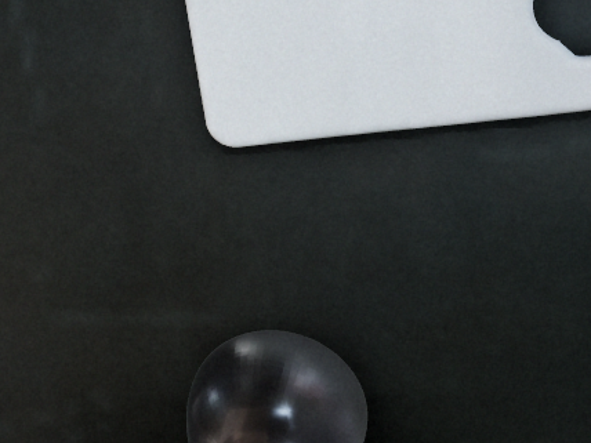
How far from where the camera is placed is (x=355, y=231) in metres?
0.207

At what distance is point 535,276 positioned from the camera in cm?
20.3

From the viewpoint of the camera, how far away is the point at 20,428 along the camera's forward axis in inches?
9.87

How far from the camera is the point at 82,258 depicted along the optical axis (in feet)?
0.735

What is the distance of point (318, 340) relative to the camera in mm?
221

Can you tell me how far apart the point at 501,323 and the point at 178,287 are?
0.107 meters

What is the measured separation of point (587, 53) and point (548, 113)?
2.1 cm

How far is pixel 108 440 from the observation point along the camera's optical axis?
0.247m

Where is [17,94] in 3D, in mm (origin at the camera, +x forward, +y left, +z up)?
(209, 90, 41)

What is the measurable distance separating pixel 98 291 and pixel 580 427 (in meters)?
0.168

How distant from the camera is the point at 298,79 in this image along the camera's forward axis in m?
0.187

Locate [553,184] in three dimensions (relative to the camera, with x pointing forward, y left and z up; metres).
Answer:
(0.193, -0.077, 0.011)

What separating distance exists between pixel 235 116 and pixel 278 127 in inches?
0.52

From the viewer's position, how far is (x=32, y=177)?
217 millimetres

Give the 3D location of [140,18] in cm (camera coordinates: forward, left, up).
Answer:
(19.5, 4.7, 6.2)

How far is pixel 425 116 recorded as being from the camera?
0.185 m

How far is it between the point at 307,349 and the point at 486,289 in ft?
0.200

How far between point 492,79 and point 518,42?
12 mm
